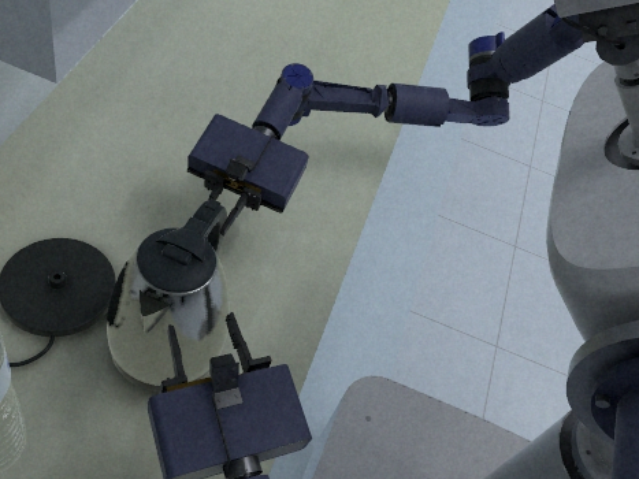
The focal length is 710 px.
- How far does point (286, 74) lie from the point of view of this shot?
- Approximately 1.086 meters.
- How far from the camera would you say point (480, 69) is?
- Approximately 1.189 meters.
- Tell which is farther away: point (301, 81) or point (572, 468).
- Point (301, 81).
